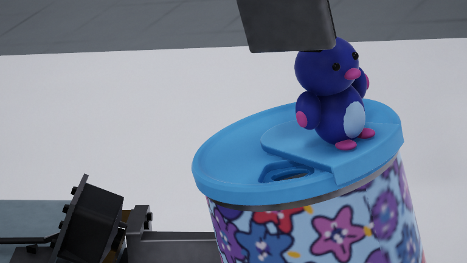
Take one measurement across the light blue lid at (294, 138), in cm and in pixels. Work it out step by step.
Real size ≈ 6.8 cm
Edge pixels: (207, 196), (365, 92)
Size in pixels = √((365 - 207)² + (196 - 92)²) = 189 px
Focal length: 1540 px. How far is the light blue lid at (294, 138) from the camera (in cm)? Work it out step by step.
Distance = focal length × real size / size in pixels = 1540 × 6.8 / 189 = 55.4 cm
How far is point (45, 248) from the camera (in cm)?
61.1
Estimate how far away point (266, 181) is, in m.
0.549
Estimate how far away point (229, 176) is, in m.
0.554
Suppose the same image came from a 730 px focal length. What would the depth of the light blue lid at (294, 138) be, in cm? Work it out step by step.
Distance = focal length × real size / size in pixels = 730 × 6.8 / 189 = 26.3 cm
